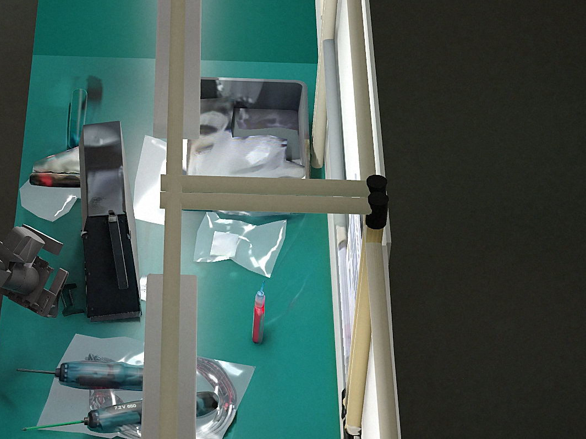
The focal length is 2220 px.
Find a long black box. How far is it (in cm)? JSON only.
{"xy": [104, 233], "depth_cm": 452.3}
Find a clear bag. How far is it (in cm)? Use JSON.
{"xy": [212, 234], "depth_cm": 485.1}
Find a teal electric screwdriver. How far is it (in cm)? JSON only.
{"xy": [120, 374], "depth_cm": 446.3}
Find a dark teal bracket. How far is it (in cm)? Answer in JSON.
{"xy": [67, 297], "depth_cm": 471.0}
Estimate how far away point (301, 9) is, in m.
5.552
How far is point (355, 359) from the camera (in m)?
3.834
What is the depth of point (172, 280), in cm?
344.4
